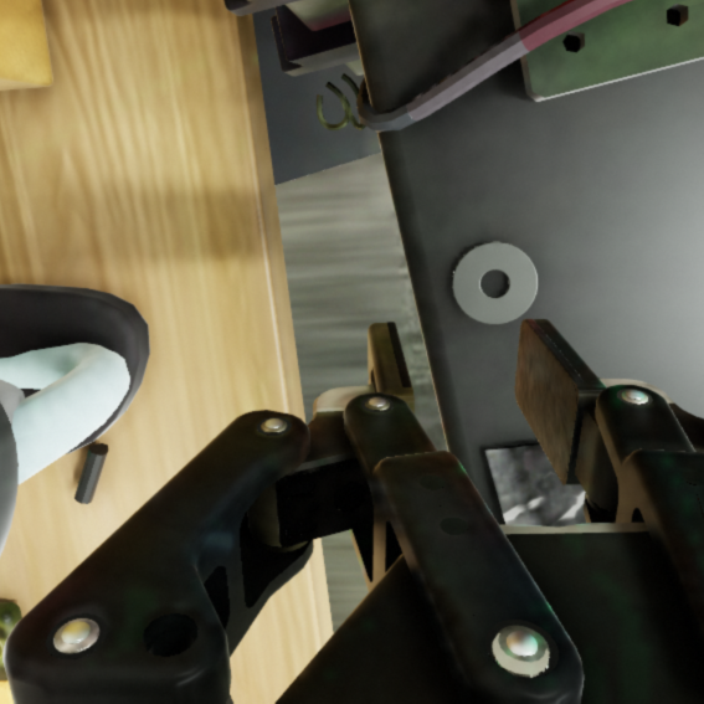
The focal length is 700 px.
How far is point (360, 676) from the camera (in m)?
0.073
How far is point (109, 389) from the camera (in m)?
0.249
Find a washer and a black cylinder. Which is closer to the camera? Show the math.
Washer: at (468, 278), depth ≈ 20.9 cm
Black cylinder: at (87, 497), depth ≈ 33.5 cm
Compare the depths: 20.9 < 33.5
Answer: washer
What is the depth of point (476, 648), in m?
0.069
